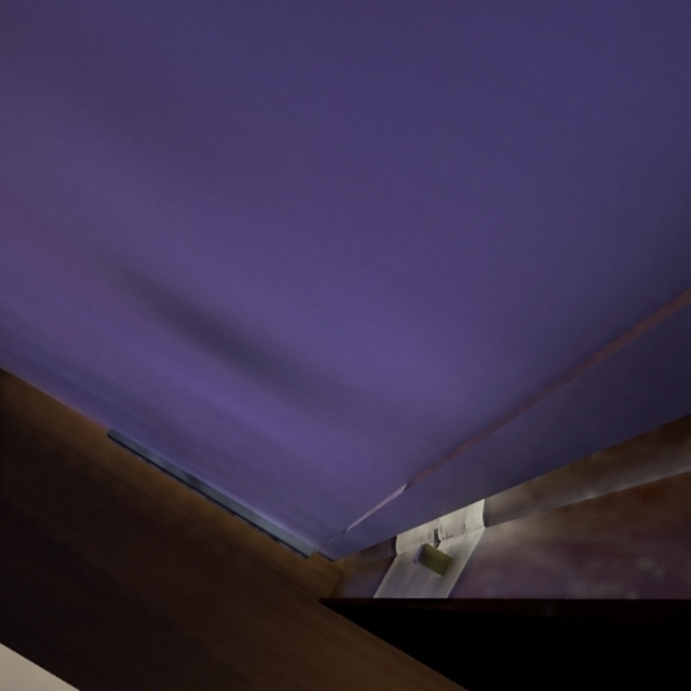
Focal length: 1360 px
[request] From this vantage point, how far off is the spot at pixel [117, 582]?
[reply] 175.6 cm
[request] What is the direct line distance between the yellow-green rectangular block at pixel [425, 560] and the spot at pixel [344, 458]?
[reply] 7.5 cm
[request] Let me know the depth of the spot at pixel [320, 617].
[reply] 176.6 cm
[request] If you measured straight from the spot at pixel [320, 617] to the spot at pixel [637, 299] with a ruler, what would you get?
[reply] 153.3 cm
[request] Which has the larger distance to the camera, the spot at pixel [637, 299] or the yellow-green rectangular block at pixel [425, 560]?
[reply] the yellow-green rectangular block at pixel [425, 560]
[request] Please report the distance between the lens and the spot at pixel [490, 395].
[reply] 42.8 cm
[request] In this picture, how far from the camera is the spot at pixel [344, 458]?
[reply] 75.8 cm
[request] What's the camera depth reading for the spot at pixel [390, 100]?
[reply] 25.4 cm
